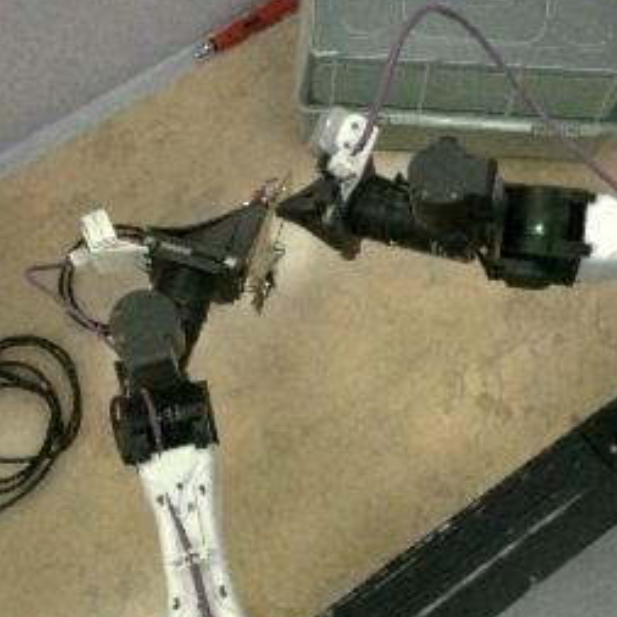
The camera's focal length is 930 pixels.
How far away does the metal key holder plate at (259, 286) sit from the point where this was shot?
[A] 89.0 in [B] 59.9 in [C] 40.3 in [D] 27.1 in
Answer: C
the spot at (452, 415) further than 110 in from cam
[A] Yes [B] No
Answer: B
Looking at this photo, what's the depth of the red electric screwdriver at (228, 40)?
[A] 24.4 in [B] 11.3 in [C] 114.2 in [D] 52.8 in
Answer: D
